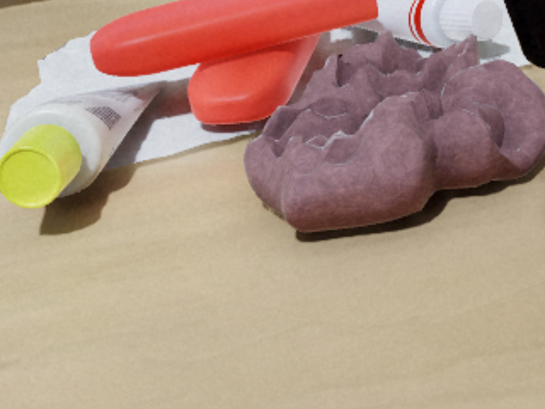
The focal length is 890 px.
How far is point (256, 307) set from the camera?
233 mm

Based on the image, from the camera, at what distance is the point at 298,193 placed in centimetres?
24.3

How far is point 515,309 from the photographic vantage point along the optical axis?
0.699 ft

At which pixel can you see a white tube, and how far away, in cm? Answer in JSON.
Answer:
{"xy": [96, 138], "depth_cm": 29.5}

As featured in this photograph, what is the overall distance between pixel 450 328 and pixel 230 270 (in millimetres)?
67

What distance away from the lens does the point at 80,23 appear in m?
0.510

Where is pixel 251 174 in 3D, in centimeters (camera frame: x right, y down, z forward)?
(-0.7, -0.9, 27.5)

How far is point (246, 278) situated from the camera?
24.5cm

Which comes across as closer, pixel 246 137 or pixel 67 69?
pixel 246 137

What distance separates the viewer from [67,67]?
420 millimetres

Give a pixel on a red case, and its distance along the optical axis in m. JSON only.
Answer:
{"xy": [210, 29], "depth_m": 0.329}

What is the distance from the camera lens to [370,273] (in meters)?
0.237

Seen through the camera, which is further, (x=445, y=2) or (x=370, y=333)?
(x=445, y=2)

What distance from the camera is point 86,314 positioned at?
244 mm

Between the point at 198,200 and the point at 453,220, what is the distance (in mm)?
85

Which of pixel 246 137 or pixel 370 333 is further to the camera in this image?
pixel 246 137

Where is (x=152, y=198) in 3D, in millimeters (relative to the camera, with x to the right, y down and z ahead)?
(-40, -2, 298)

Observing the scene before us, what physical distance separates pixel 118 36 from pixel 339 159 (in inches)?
4.75

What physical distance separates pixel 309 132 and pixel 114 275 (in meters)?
0.077

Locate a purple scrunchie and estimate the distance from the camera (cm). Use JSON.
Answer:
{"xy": [310, 155], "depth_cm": 25.3}
